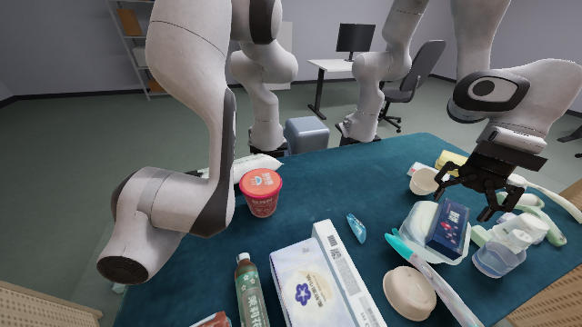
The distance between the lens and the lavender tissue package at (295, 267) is 0.368 meters.
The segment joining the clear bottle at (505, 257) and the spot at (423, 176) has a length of 0.313 meters.
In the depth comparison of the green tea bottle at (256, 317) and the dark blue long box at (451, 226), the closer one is the green tea bottle.
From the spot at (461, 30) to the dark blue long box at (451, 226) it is 0.481 meters.
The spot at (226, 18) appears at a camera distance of 0.292 meters.
